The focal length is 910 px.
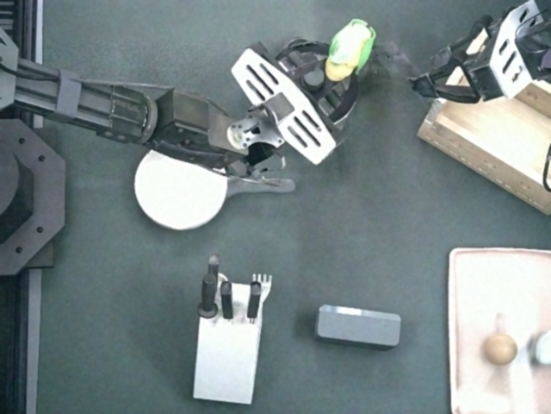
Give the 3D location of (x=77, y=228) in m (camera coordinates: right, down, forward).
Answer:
(-0.255, 0.028, 1.172)

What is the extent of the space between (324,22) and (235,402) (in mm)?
534

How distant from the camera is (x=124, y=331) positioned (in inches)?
44.78

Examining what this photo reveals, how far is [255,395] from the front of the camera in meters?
1.122

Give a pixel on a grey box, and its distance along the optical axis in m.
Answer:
(340,330), 1.094 m

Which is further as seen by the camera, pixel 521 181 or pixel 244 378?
pixel 521 181

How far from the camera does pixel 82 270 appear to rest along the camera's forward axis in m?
1.157

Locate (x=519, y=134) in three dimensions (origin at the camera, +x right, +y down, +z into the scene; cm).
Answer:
(32.8, -9.8, 121.9)

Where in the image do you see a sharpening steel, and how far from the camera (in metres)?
[203, 307], 1.012 metres

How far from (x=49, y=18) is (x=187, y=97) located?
48.1 cm

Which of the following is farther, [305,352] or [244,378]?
[305,352]

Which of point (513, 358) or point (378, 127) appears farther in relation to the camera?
point (378, 127)

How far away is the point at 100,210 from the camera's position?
1180mm

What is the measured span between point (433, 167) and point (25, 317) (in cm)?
56.1

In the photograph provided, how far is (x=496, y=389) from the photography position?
113.3 cm

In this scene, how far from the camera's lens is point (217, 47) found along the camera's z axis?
1.251m

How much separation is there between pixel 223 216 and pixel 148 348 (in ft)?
0.637

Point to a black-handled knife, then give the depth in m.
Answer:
(253, 299), 0.987 m

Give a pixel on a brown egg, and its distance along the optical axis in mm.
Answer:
(496, 349), 1114 mm

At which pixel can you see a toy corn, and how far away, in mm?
[363,55], 1057 mm

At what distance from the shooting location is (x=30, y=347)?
1.128 meters

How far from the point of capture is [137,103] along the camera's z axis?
863 mm
